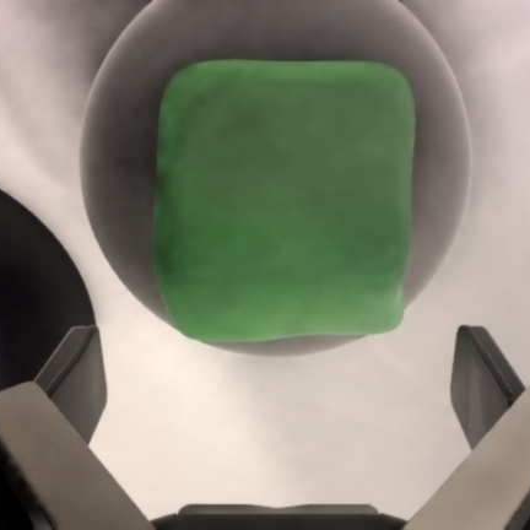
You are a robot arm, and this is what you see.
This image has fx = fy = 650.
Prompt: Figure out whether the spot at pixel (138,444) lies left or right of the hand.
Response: Left for the spot at pixel (138,444).

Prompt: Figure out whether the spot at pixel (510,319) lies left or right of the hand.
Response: Right for the spot at pixel (510,319).

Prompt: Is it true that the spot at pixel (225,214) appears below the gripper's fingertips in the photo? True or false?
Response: False.

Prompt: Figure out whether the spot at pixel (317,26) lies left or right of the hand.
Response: Right for the spot at pixel (317,26).

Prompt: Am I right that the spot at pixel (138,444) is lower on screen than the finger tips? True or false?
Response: True.

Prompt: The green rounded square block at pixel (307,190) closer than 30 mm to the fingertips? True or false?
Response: false

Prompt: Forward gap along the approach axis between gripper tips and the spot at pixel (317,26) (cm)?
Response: Estimated 7.7 cm.

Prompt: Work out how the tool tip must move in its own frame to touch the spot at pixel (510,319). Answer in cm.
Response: Move 11.2 cm right, 6.3 cm down and 13.5 cm forward.

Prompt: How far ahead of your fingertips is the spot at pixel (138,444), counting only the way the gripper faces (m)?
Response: That'd be 0.141 m.

